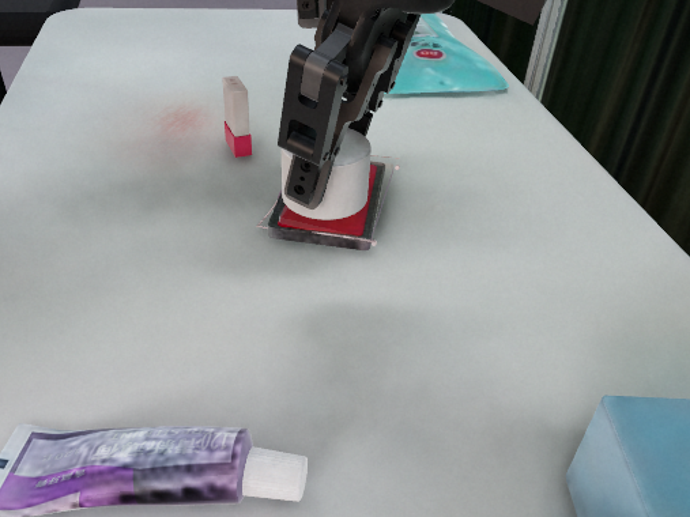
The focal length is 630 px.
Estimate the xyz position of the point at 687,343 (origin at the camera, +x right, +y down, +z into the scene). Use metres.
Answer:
(0.239, 0.059, 0.430)

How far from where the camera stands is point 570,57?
0.956 meters

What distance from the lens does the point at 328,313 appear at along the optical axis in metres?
0.434

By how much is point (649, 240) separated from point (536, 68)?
1.916 feet

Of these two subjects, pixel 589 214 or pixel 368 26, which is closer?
pixel 368 26

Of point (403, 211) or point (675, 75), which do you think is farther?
point (675, 75)

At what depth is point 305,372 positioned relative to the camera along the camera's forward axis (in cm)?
39.2

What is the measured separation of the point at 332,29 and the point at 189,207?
27.3 centimetres

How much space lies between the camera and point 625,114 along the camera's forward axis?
83.5 centimetres

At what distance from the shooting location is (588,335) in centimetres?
43.1

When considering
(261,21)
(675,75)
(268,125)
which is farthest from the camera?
(261,21)

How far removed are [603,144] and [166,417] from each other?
29.69 inches

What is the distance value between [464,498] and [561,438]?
7.5 centimetres

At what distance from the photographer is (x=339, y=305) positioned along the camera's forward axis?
1.449 ft

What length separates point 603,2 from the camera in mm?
867

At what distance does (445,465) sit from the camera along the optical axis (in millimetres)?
343

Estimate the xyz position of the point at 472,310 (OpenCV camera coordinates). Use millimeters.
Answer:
(92, 37, 445)
